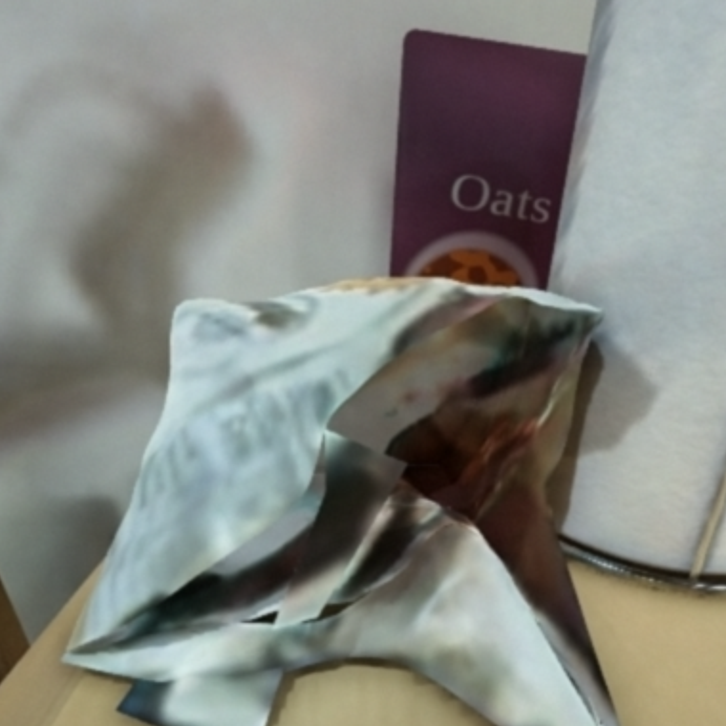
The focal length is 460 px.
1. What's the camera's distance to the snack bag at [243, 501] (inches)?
Depth: 5.3 inches.
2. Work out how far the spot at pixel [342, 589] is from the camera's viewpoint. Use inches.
The camera is 5.5 inches from the spot at pixel [342, 589].
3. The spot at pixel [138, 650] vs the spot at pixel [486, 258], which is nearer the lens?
I'd say the spot at pixel [138, 650].
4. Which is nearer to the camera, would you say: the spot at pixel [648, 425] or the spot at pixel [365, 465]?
Pretty sure it's the spot at pixel [365, 465].
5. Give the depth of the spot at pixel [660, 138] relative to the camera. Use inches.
Looks like 7.4 inches.
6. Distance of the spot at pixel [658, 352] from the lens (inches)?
It's 7.3 inches away.
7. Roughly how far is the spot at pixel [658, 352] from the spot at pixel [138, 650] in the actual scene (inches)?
About 8.6 inches.
